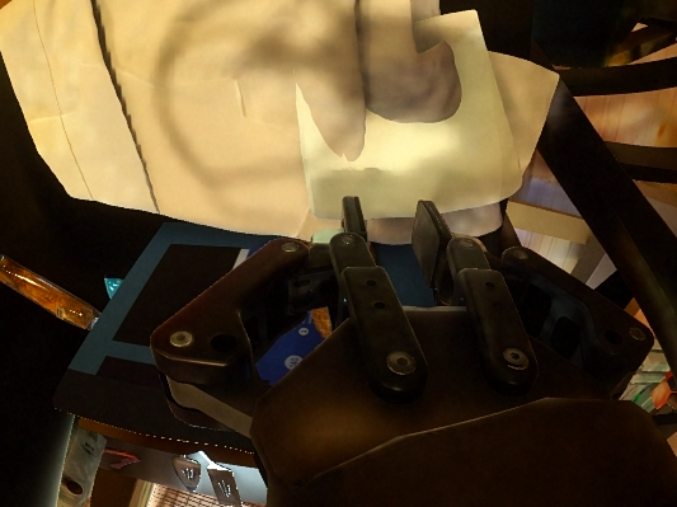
(1) Has the napkin near column 417, row 168 got more than 9.2 cm of space between it and the camera? True or false?
Solution: True
(2) What distance is pixel column 341, row 235 from the camera at?
Solution: 12.9 cm
(3) I'd like the distance from the camera to the shiny wrapped snack near column 48, row 296.
Solution: 34.1 cm
